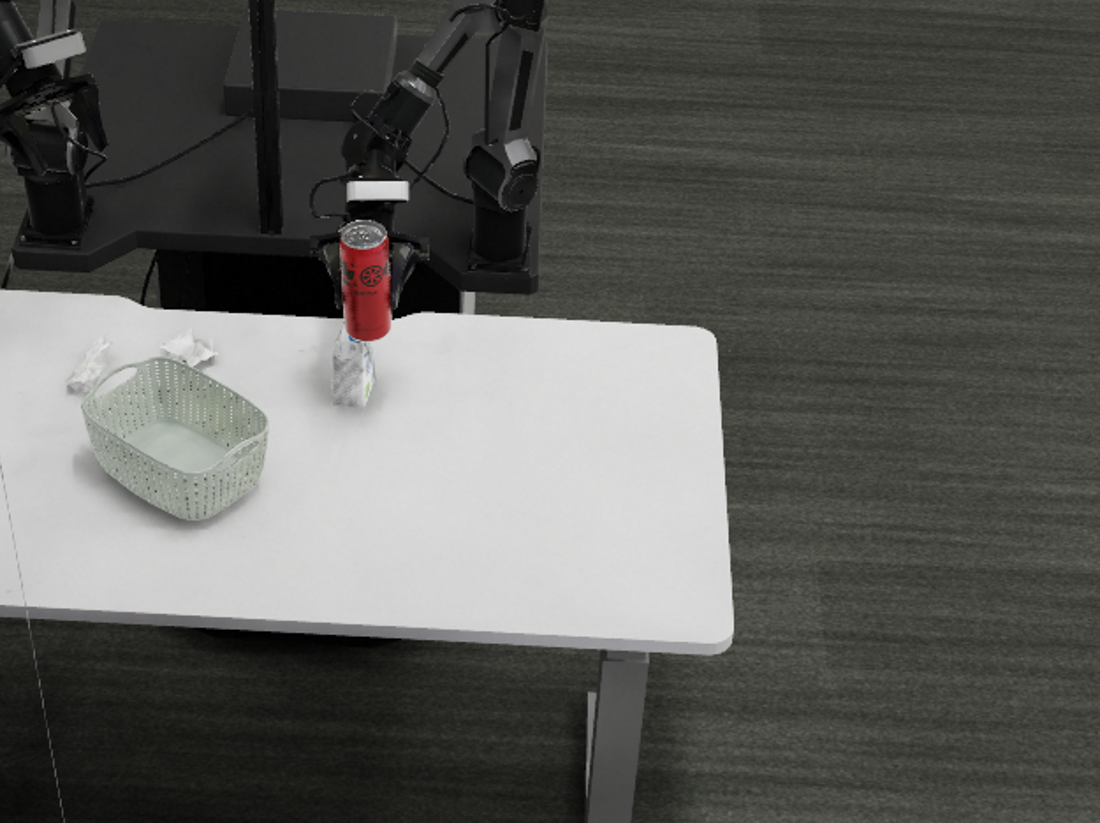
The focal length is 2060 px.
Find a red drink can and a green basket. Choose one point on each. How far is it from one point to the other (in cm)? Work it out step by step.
Red drink can: at (359, 250), depth ≈ 238.9 cm
Green basket: at (178, 473), depth ≈ 235.7 cm
Offset across the image ≈ 32.9 cm
Depth offset = 238.9 - 235.7 = 3.2 cm
Distance = √(offset across the image² + depth offset²) = √(32.9² + 3.2²) = 33.1 cm
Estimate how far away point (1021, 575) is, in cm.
351.0
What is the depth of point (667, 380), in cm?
267.3
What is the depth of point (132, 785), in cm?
308.3
